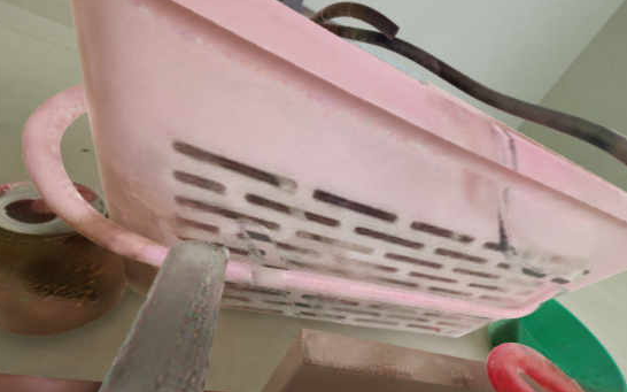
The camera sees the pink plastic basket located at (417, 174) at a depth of 13.0 cm.
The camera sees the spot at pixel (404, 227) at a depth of 15.9 cm.
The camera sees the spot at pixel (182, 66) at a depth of 10.5 cm.
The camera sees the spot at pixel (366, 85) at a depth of 9.6 cm.
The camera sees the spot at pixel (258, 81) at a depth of 10.6 cm.
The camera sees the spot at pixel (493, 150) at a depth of 11.0 cm.
